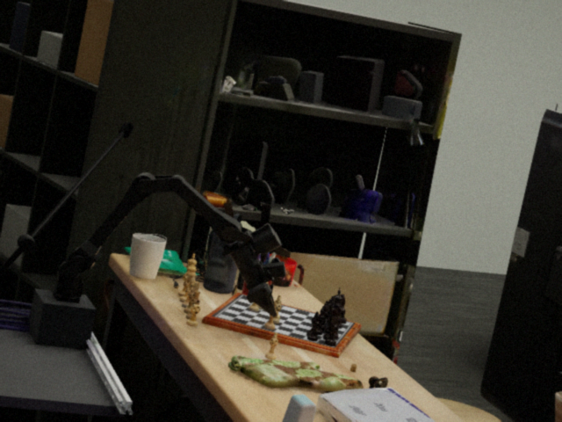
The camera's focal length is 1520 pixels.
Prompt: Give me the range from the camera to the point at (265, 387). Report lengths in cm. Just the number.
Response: 358

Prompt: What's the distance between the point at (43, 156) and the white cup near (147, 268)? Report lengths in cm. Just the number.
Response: 92

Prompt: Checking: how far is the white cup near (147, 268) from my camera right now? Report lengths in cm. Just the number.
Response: 440

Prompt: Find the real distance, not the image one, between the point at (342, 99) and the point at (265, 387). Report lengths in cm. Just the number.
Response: 192

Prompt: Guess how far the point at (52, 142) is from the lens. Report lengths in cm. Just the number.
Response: 514

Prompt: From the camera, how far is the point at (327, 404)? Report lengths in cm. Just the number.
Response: 343

